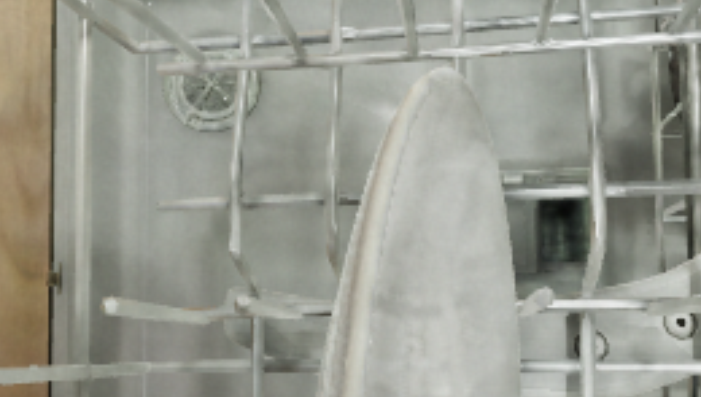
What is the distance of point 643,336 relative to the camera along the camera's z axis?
33.2 cm

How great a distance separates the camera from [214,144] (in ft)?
2.431

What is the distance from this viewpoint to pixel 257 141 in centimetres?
73.9

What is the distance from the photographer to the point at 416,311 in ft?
0.723

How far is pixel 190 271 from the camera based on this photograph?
28.59 inches

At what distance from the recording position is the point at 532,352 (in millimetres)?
335

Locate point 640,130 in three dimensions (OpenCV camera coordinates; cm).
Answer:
(21.8, -4.9, 73.2)

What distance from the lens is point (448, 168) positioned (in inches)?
9.59

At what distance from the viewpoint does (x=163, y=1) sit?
0.761 meters

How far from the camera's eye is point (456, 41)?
1.027ft
